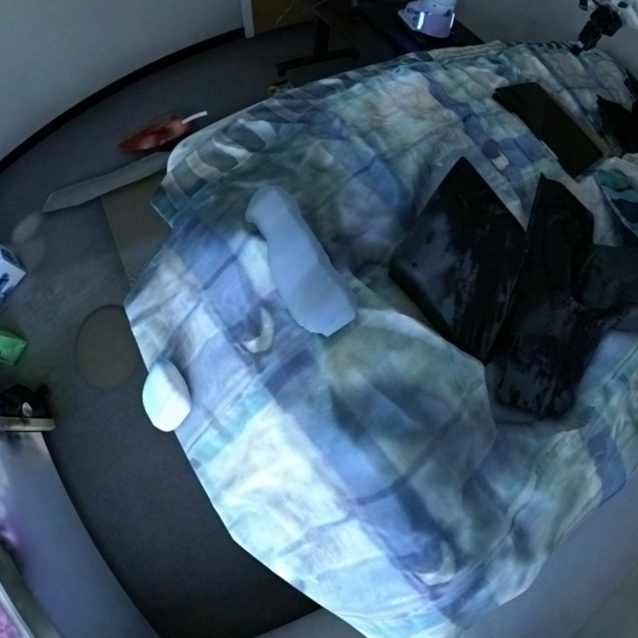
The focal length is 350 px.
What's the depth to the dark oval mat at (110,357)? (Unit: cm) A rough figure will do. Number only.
139
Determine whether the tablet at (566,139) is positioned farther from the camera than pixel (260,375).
Yes
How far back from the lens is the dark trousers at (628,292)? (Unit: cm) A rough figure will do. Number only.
40
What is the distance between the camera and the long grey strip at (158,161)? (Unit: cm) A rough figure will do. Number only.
160
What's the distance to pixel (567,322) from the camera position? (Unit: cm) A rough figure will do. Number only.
45
